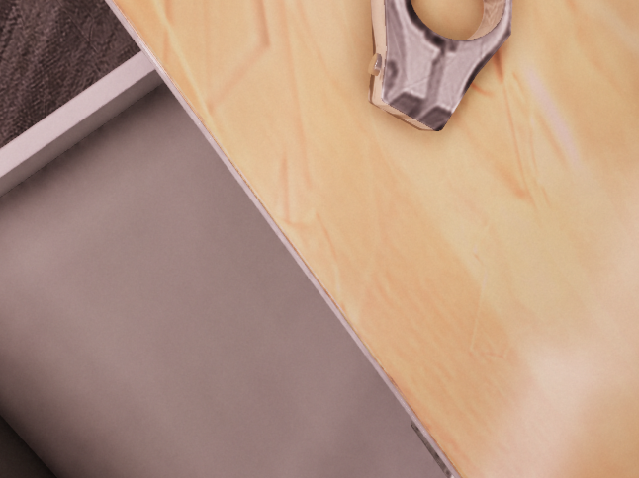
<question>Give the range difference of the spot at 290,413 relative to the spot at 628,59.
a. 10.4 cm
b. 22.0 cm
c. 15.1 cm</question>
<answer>b. 22.0 cm</answer>
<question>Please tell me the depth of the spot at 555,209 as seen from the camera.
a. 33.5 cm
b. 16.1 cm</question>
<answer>b. 16.1 cm</answer>
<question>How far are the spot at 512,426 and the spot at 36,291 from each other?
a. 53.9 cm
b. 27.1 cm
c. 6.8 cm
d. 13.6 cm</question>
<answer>b. 27.1 cm</answer>
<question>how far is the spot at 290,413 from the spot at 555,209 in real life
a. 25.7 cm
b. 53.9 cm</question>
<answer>a. 25.7 cm</answer>
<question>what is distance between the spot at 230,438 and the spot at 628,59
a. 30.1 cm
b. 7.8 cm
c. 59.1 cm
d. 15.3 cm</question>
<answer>a. 30.1 cm</answer>
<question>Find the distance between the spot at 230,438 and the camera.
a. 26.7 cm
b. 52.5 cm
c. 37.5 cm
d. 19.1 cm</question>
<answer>c. 37.5 cm</answer>
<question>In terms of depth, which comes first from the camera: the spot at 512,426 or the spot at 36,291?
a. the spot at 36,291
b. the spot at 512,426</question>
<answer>b. the spot at 512,426</answer>
